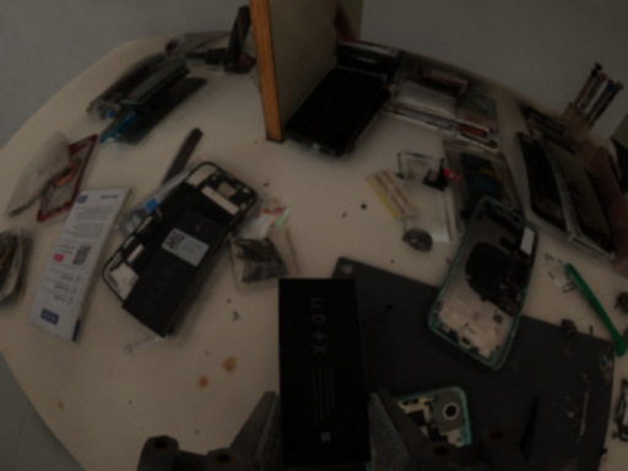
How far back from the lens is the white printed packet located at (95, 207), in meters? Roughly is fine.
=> 0.24
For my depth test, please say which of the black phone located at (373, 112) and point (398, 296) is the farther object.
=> black phone located at (373, 112)
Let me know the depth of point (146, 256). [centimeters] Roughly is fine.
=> 21
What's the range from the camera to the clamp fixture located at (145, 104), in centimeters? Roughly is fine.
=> 29
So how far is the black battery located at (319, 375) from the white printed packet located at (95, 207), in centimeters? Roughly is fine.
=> 28
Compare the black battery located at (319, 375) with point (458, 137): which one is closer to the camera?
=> black battery located at (319, 375)
